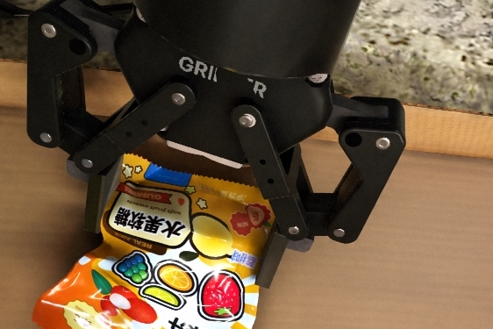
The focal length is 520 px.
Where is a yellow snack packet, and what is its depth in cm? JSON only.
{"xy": [178, 262], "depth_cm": 23.9}
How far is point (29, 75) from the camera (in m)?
0.197
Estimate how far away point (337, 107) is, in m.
0.197
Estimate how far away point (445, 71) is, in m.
0.355
